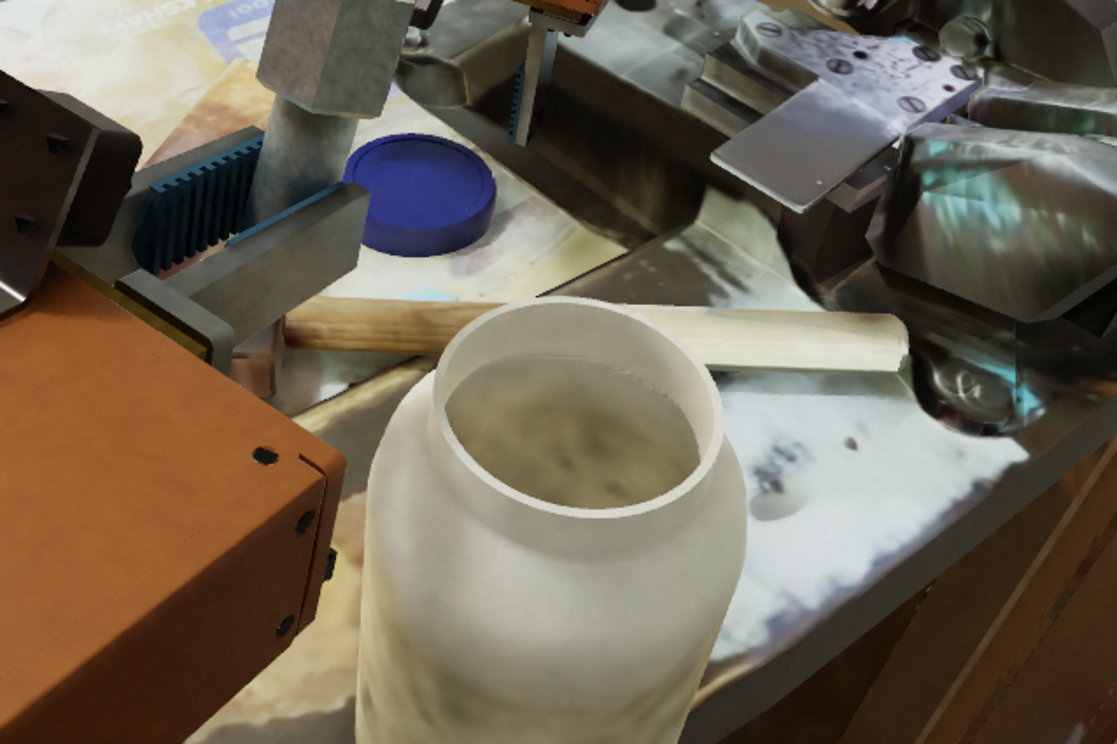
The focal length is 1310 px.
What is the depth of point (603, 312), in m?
0.364
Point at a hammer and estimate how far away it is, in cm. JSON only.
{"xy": [793, 343], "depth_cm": 57.1}
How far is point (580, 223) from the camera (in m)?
0.683
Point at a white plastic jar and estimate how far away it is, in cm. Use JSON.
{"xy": [615, 470], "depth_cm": 42.5}
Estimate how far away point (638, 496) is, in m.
0.425
